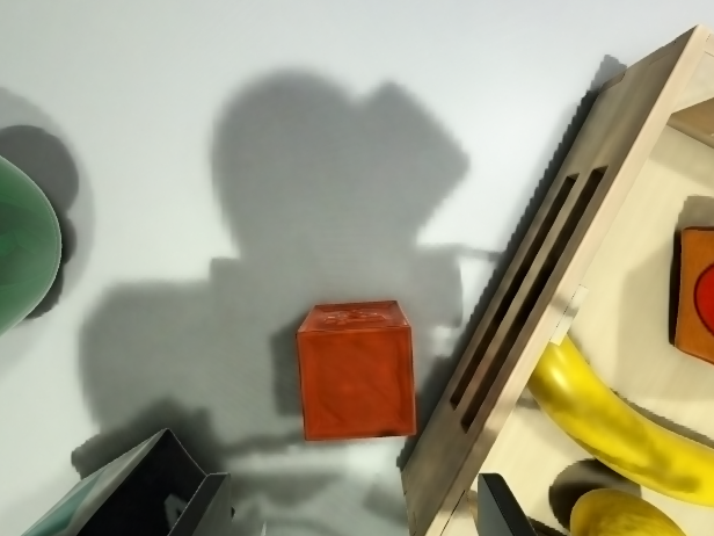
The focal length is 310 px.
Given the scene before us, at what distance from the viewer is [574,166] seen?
170 mm

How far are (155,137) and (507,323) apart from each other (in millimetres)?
238

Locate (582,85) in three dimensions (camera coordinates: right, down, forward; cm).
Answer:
(13.9, -11.3, 17.9)

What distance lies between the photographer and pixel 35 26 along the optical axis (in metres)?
0.182

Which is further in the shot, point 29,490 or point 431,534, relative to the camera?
point 29,490

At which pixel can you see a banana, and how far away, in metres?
(558, 377), 0.163 metres

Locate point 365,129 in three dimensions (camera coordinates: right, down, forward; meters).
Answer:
(0.005, -0.088, 0.185)

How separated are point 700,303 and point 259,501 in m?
0.297

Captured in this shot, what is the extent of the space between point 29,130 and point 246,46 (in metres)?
0.147

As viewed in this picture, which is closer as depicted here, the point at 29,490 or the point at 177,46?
the point at 177,46

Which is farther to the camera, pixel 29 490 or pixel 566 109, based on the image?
pixel 29 490

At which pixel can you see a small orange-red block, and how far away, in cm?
(340, 370), 14.9 cm

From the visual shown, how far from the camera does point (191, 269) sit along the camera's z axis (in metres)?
0.199

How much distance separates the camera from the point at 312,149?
188mm

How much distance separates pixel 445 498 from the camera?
0.157 meters

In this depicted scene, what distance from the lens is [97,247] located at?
0.652 ft

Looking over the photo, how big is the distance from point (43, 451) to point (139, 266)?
14.3cm

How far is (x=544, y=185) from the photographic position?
0.613 feet

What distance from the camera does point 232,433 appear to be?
0.212m
